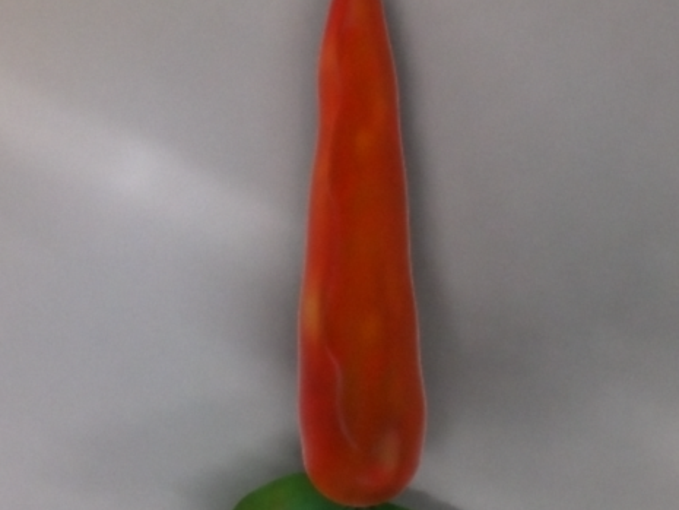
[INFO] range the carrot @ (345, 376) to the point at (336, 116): 3.1 inches
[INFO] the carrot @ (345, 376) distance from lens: 8.2 inches
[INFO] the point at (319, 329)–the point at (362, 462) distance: 1.7 inches
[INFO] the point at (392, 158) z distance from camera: 8.1 inches
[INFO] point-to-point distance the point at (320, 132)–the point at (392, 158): 0.9 inches
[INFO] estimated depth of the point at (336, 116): 8.0 inches
